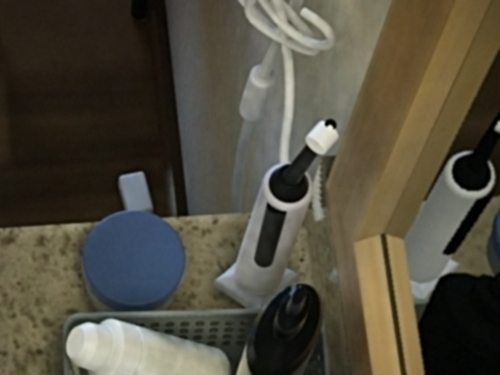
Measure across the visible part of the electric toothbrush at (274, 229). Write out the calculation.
Physical size ~ 2.7 cm
Edges: (250, 220), (296, 237)
Size in pixels = sqrt((296 - 250)**2 + (237 - 220)**2) = 49 px
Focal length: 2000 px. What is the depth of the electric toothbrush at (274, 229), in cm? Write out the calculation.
Distance from the camera = focal length * physical size / size in pixels = 2000 * 2.7 / 49 = 110.2 cm
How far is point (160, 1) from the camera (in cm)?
213.3
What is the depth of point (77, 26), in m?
2.214
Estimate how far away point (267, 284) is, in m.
1.158
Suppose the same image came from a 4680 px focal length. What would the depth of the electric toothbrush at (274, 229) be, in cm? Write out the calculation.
Distance from the camera = focal length * physical size / size in pixels = 4680 * 2.7 / 49 = 257.9 cm
